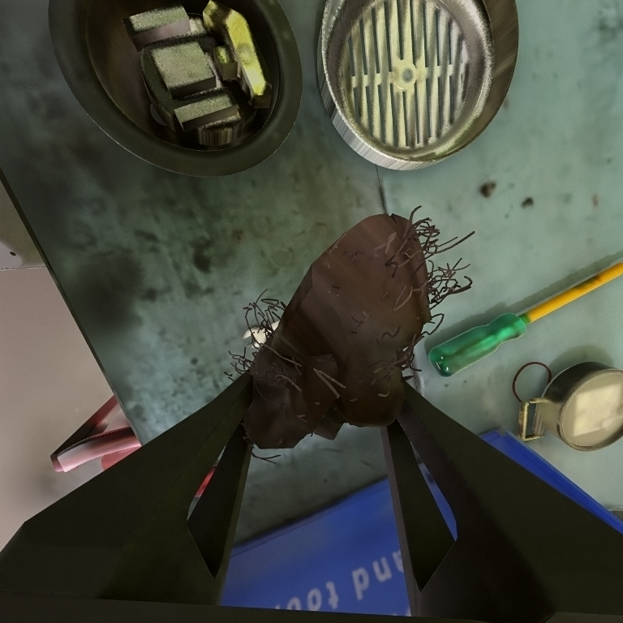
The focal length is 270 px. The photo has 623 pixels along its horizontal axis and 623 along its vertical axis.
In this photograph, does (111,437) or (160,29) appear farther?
(111,437)

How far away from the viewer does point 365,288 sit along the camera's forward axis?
0.204 ft

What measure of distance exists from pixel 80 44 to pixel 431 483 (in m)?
0.352

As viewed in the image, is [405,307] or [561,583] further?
[405,307]

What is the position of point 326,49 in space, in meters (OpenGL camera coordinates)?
(0.009, 0.155, -0.160)

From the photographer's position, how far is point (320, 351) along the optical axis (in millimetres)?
77

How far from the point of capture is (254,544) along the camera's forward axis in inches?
9.78

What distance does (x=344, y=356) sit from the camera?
6.9 cm

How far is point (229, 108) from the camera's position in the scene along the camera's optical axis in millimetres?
142

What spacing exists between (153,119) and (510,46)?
21.3cm

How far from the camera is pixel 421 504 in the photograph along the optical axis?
0.270 ft

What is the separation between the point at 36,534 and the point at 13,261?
88.5 centimetres

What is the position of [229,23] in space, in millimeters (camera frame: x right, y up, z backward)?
(-41, 144, -136)

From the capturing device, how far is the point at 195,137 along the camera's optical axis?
0.153 meters

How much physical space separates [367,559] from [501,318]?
21.1cm

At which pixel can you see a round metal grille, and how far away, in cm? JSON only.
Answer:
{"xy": [473, 41], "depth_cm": 17.3}

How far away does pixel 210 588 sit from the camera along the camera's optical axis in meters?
0.070

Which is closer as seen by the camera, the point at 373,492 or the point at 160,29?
the point at 160,29
